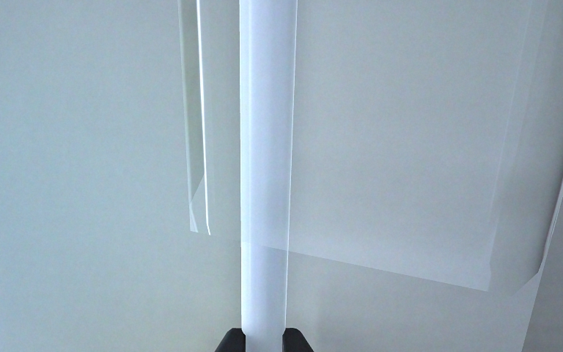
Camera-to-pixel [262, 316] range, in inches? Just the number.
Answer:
4.1
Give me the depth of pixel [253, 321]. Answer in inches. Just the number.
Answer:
4.1
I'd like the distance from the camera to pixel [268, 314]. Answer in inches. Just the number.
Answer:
4.1
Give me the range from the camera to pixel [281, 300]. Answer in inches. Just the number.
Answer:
4.1
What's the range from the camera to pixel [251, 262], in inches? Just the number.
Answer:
3.9
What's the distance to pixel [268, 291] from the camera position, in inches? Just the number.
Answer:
4.0
